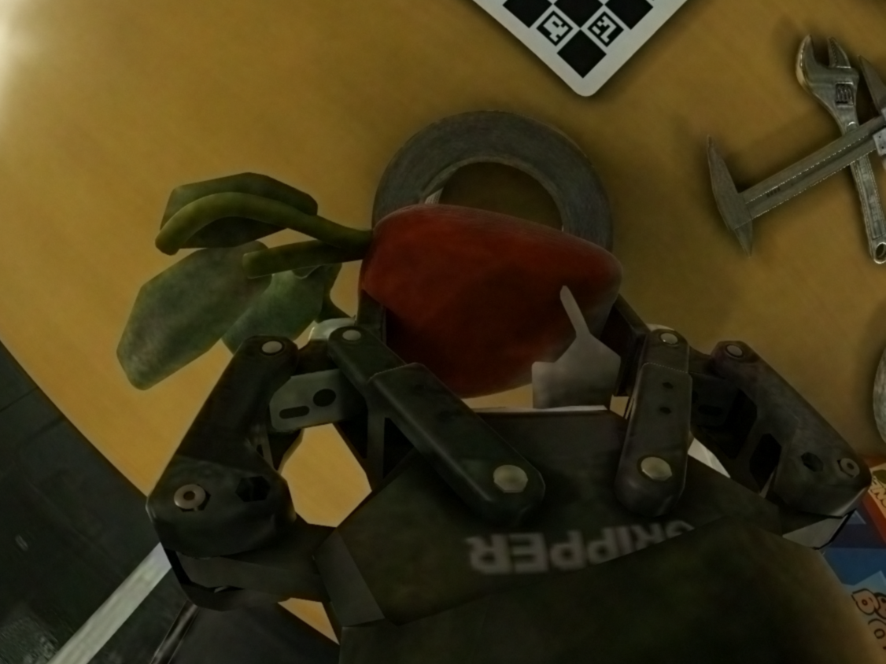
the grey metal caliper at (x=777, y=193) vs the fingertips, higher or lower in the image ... Higher.
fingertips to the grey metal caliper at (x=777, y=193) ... 20.3 cm.
